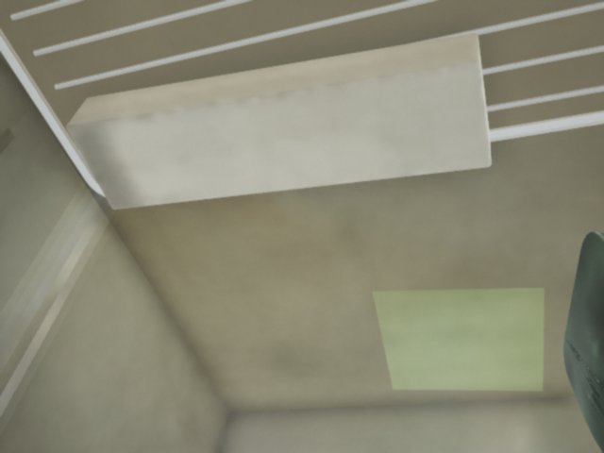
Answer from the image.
Question: How far does the long rectangular block located at (x=327, y=130) lie from the point of view of this shot, in centimetres?
Answer: Along the camera's viewing axis, the long rectangular block located at (x=327, y=130) is 15.4 cm out.

Question: Tell me the distance from the viewpoint to the spot at pixel (x=295, y=179). [centimetres]
Answer: The camera sees the spot at pixel (x=295, y=179) at a depth of 16.5 cm.

Question: The spot at pixel (x=313, y=176) — depth, in centimetres?
Answer: The camera is separated from the spot at pixel (x=313, y=176) by 16.3 cm.

